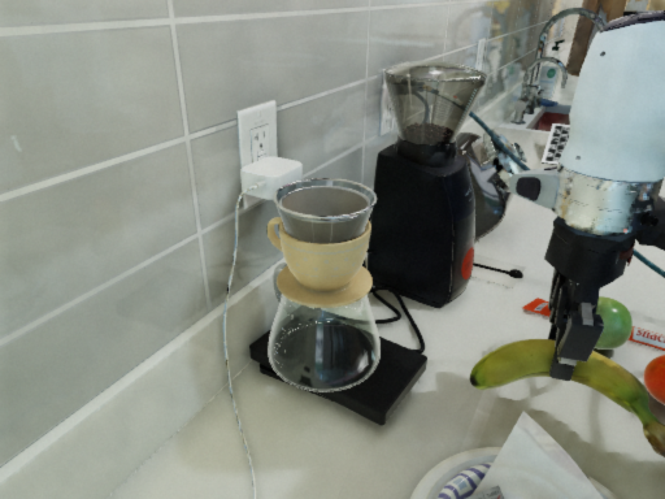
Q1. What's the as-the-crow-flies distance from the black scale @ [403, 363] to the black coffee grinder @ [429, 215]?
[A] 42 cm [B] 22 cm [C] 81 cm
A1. [B] 22 cm

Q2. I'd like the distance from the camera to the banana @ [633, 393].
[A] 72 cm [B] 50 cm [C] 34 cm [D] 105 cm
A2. [B] 50 cm

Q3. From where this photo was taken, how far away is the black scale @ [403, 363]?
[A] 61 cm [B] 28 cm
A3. [A] 61 cm

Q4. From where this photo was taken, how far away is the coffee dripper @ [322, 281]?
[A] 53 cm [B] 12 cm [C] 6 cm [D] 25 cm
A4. [A] 53 cm

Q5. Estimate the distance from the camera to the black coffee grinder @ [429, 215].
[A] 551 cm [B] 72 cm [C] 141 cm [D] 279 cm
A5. [B] 72 cm

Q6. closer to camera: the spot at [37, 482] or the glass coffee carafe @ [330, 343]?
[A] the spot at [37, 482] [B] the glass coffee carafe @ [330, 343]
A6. [A] the spot at [37, 482]

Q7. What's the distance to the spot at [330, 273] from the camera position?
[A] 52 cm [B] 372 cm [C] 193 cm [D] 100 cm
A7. [A] 52 cm

